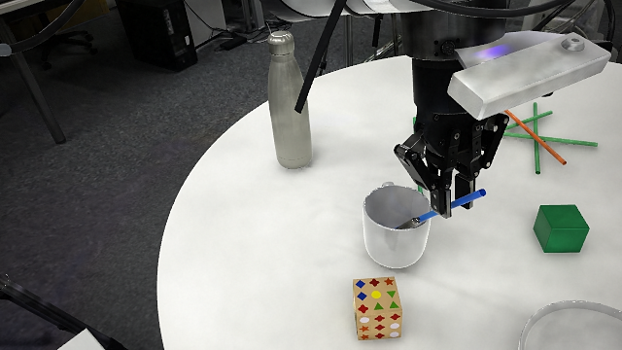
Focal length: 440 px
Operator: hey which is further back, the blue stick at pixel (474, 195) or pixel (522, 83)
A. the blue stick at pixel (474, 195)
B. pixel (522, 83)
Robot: A. the blue stick at pixel (474, 195)
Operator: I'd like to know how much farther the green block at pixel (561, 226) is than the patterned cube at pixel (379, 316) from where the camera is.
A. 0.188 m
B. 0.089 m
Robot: B. 0.089 m
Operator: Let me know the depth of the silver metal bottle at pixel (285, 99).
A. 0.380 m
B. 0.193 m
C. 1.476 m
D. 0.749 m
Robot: D. 0.749 m
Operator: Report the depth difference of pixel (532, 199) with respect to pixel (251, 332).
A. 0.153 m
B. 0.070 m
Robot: A. 0.153 m
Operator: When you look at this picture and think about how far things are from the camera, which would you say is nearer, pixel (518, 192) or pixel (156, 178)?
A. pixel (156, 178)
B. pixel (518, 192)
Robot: B. pixel (518, 192)
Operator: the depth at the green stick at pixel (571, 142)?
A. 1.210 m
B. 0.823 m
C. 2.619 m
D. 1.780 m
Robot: B. 0.823 m
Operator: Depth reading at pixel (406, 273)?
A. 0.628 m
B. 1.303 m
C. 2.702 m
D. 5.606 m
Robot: A. 0.628 m
